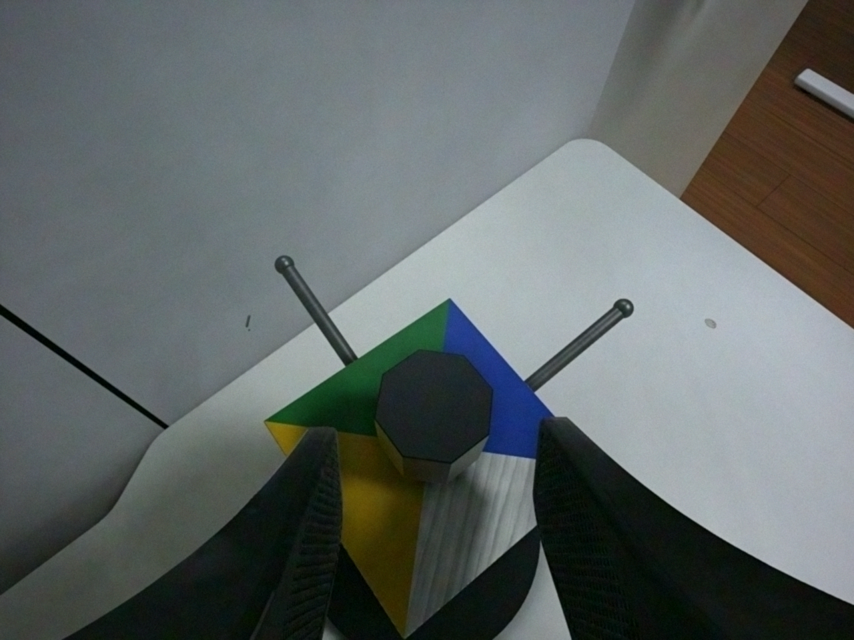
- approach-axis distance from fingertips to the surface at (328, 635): 4.3 inches
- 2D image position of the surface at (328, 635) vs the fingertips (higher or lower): Lower
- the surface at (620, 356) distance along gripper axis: 9.1 inches
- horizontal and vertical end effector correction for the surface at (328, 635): Left 2.1 inches, then down 7.6 inches
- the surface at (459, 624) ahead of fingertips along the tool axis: 4.0 inches
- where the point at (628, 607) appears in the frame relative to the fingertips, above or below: Below
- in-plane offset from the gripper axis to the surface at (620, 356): Right 5.2 inches, then down 3.6 inches
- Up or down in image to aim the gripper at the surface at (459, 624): Down
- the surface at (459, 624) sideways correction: Right 0.6 inches
